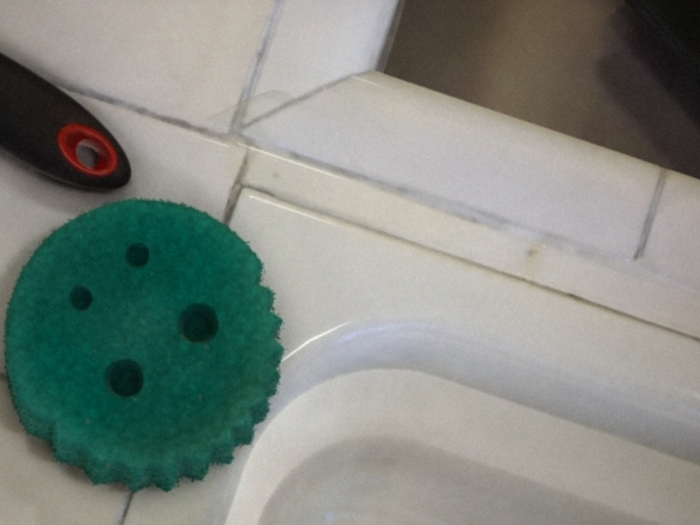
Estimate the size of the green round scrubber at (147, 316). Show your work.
Physical size ≈ 10.2 cm
Endpoints: (121, 483), (166, 200)
Size in the image = sqrt((166 - 121)^2 + (483 - 200)^2) = 287 px
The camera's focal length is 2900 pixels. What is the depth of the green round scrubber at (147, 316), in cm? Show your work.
Distance = focal length * physical size / size in the image = 2900 * 10.2 / 287 = 103.1 cm
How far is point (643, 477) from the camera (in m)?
1.130
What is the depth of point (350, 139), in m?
1.078
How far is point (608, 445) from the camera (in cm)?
109.6
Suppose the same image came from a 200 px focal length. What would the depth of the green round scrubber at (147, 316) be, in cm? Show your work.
Distance = focal length * physical size / size in the image = 200 * 10.2 / 287 = 7.1 cm
